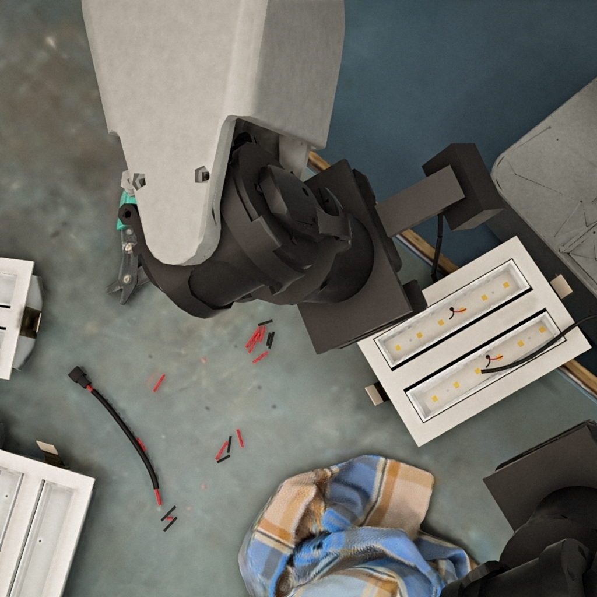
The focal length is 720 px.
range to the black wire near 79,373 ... 634 millimetres
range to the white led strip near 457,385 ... 564 millimetres
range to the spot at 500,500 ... 406 millimetres
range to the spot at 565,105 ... 1195 millimetres
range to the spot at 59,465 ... 622 millimetres
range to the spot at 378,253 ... 425 millimetres
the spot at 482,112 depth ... 1463 millimetres
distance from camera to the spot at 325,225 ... 331 millimetres
